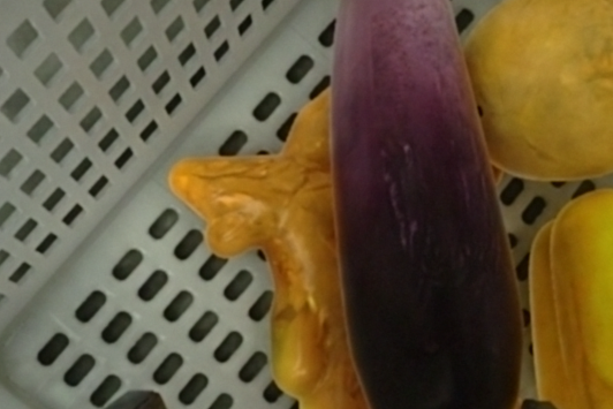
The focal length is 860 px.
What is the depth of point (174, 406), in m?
0.252
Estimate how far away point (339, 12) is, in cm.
23.2
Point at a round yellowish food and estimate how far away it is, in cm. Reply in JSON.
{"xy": [557, 54], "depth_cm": 22.2}
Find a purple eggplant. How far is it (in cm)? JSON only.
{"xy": [438, 207], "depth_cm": 20.4}
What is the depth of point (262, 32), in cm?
25.9
